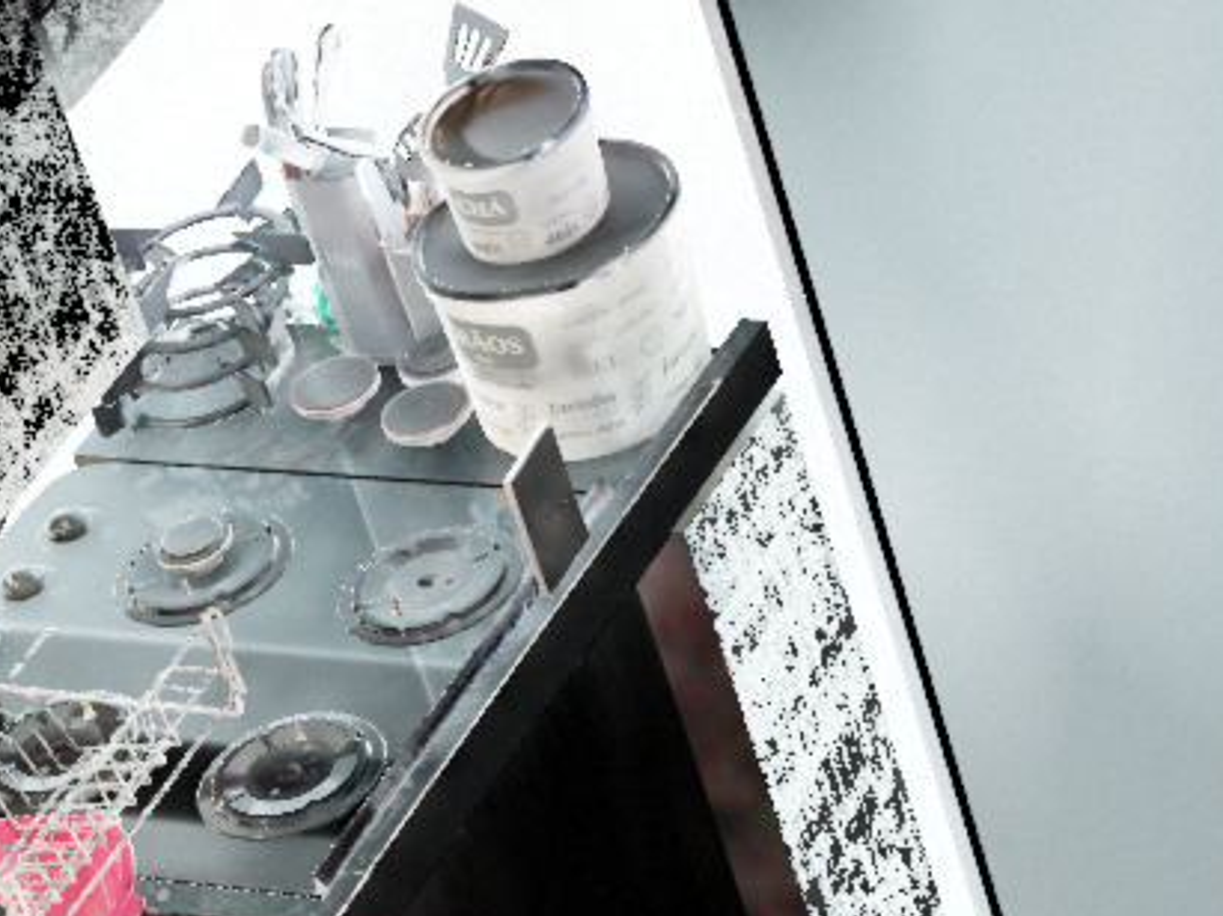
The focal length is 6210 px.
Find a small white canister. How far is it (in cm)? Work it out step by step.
Location: (483, 212)
Edges: (458, 229), (601, 163)
Span in pixels = sqrt((601 - 458)^2 + (229 - 163)^2) = 157 px
Physical span ≈ 13.1 cm
Distance from the camera = focal length * physical span / span in pixels = 6210 * 13.1 / 157 = 518.2 cm
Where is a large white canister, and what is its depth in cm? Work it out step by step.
Location: (593, 337)
Edges: (467, 388), (702, 308)
Span in pixels = sqrt((702 - 467)^2 + (388 - 308)^2) = 248 px
Physical span ≈ 20.8 cm
Distance from the camera = focal length * physical span / span in pixels = 6210 * 20.8 / 248 = 520.8 cm
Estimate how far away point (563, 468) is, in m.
5.024
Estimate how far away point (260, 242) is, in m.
5.429
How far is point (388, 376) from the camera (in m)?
5.447
